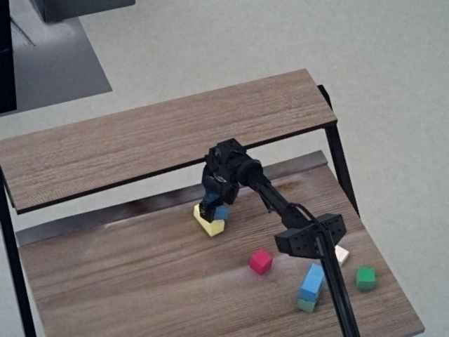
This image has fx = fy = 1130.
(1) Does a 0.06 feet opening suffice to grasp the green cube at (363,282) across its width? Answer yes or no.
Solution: No.
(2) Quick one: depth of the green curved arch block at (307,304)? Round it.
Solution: 7 feet.
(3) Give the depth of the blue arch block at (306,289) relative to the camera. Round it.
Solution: 7 feet.
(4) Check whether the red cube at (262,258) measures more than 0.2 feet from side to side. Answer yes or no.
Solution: No.
